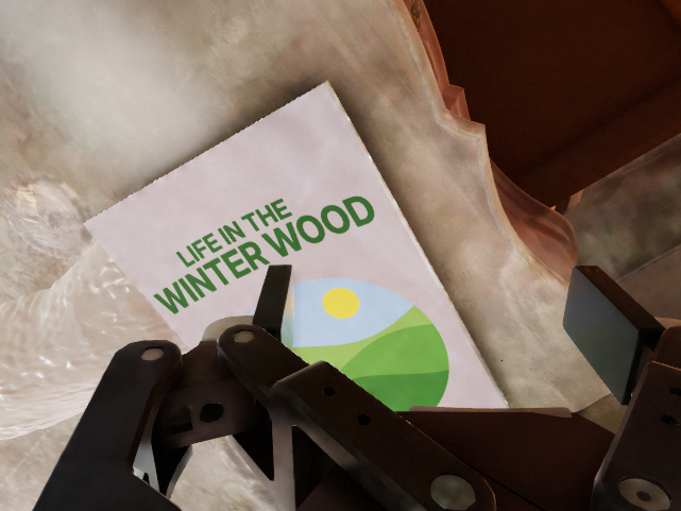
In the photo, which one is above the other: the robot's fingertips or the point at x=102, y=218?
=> The point at x=102, y=218
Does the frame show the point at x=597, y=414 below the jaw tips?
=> Yes
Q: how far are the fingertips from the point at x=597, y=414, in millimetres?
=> 196 millimetres
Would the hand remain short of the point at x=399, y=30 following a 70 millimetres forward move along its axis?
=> Yes
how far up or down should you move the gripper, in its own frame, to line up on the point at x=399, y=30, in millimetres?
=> Up by 73 millimetres
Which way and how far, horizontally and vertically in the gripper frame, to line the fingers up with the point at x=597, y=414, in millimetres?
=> Right by 120 millimetres, down by 126 millimetres
